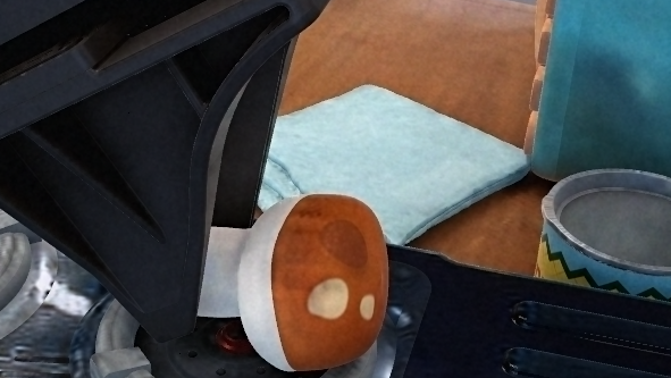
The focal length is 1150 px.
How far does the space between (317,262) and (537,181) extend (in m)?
0.26

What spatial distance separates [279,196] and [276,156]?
2.3 cm

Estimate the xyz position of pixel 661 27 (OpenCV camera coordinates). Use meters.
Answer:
(0.129, -0.064, 0.452)

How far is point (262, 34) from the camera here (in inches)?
9.47

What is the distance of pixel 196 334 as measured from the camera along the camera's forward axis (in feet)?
1.08

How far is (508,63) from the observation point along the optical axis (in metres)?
0.65

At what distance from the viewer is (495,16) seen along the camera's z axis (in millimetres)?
706

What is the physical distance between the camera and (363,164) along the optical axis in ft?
1.68

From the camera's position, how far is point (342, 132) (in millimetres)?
538

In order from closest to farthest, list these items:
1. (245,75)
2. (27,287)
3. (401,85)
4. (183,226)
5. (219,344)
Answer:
1. (245,75)
2. (183,226)
3. (219,344)
4. (27,287)
5. (401,85)

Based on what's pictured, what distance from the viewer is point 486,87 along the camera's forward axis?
24.20 inches

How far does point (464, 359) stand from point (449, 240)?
0.511 ft

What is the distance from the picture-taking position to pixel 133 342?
0.33 meters

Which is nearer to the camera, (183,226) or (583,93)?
(183,226)

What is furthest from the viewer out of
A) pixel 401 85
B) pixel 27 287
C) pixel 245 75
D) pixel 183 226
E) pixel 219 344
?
pixel 401 85

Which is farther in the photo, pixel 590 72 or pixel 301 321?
pixel 590 72

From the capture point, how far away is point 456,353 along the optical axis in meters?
0.33

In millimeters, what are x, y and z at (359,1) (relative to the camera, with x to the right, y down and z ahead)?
(15, -116, 713)

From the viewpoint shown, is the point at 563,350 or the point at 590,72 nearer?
the point at 563,350

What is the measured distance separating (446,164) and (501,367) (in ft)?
0.66

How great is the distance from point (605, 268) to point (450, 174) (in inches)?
5.71

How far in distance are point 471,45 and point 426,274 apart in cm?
32.4

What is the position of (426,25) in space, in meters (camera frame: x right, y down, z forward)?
(0.054, -0.098, 0.686)
